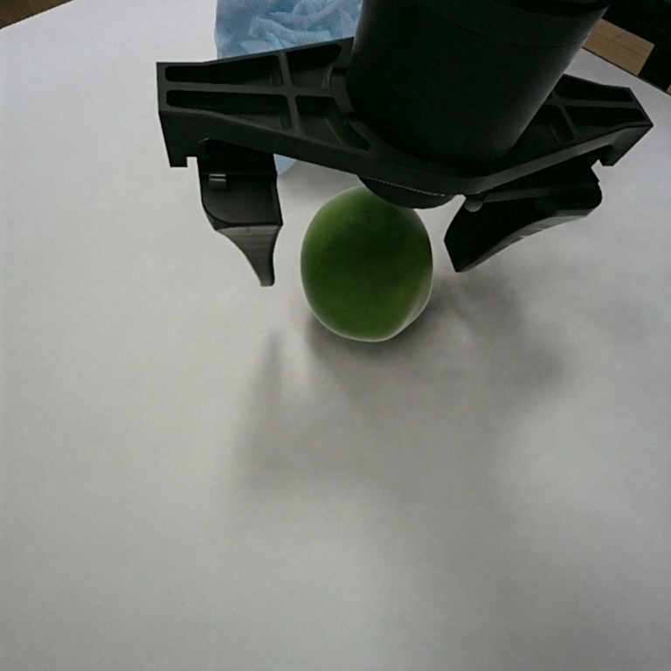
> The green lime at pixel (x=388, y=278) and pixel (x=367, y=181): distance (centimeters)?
4.5 cm
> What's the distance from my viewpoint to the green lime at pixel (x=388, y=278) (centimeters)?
17.7 cm
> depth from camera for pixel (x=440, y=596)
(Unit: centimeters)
17.2 cm
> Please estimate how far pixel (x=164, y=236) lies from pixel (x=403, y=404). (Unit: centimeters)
18.6 cm
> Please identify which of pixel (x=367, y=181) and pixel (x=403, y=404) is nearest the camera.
Pixel (x=367, y=181)
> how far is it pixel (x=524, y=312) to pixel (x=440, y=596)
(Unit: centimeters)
14.4 cm
